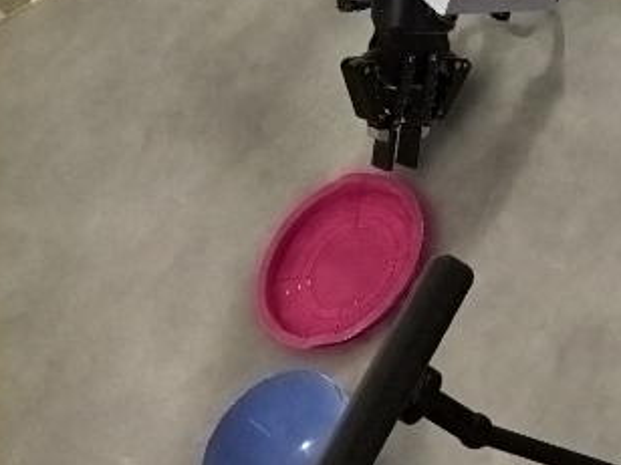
the surface at [603, 248] z-depth ... 1.95m
the surface at [408, 232] depth estimate ... 2.09m
3D distance between the surface at [93, 188] and the surface at [408, 232] ... 0.42m
camera range to the surface at [107, 383] ... 2.22m
greater camera distance (the surface at [41, 214], the surface at [597, 268]) ... the surface at [41, 214]
